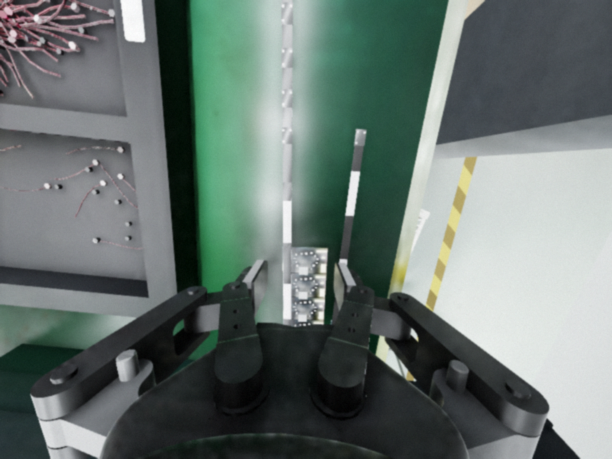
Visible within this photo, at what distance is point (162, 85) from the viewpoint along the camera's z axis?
0.12 m

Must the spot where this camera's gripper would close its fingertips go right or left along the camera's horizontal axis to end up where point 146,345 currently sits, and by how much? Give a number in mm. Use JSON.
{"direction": "left", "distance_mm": 52}

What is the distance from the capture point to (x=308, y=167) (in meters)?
0.15

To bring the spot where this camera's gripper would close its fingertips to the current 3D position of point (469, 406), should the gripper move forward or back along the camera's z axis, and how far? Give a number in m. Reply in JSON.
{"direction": "back", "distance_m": 0.091}

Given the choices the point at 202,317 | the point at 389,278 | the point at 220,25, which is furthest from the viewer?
the point at 389,278

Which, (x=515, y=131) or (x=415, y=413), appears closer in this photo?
(x=415, y=413)

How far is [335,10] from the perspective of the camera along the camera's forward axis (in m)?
0.13

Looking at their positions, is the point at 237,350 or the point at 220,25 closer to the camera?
the point at 237,350

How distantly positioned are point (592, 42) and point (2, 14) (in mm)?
351

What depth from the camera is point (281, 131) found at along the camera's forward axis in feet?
0.48

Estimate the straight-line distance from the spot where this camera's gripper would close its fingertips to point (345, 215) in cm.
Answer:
5.6

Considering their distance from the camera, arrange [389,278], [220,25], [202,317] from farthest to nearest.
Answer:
[389,278] → [220,25] → [202,317]

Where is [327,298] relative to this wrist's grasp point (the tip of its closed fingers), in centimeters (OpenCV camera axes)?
(2.2, 2.6, 3.2)

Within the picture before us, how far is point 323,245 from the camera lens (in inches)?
6.71

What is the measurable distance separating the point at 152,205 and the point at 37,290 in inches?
4.47

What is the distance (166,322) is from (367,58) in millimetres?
178

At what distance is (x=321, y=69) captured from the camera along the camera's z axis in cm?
13.7

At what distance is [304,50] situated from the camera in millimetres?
134

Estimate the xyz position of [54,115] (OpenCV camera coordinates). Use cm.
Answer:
(-14.1, -6.4, 12.0)

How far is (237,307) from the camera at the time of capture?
0.08 meters

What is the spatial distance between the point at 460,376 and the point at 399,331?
0.123ft

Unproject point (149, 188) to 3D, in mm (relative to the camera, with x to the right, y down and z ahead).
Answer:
(-95, -25, 130)

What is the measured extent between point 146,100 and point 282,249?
123mm

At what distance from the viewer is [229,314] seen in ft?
0.26

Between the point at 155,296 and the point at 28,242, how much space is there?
0.373 feet

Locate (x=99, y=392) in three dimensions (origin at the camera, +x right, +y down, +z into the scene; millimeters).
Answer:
(-60, 47, 62)

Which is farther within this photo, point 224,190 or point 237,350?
point 224,190
